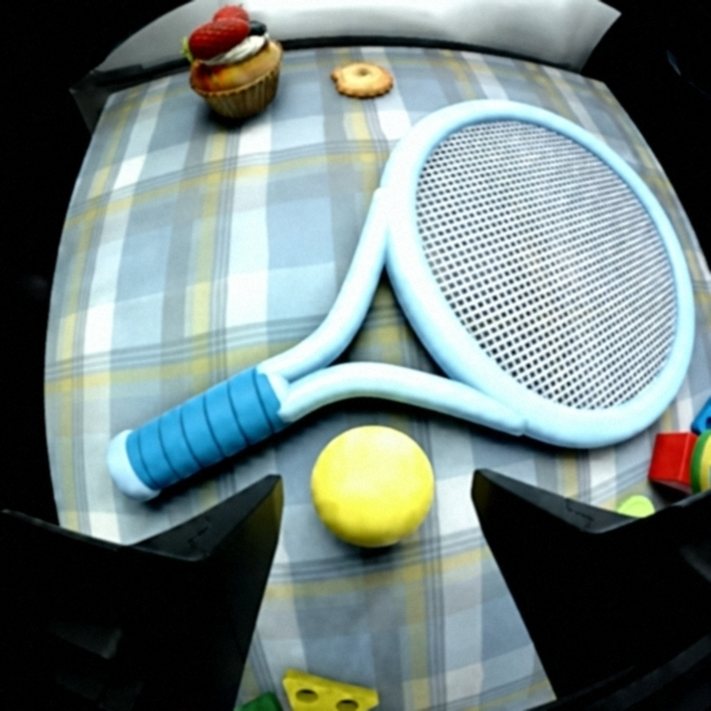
* **dist the yellow triangle @ (328, 692) to the small tan cookie @ (370, 82):** 36 centimeters.
* **sensor-to-strawberry cupcake @ (233, 40) distance:** 13 centimeters.
* **dist the red block @ (674, 445) to pixel (252, 412):** 23 centimeters.
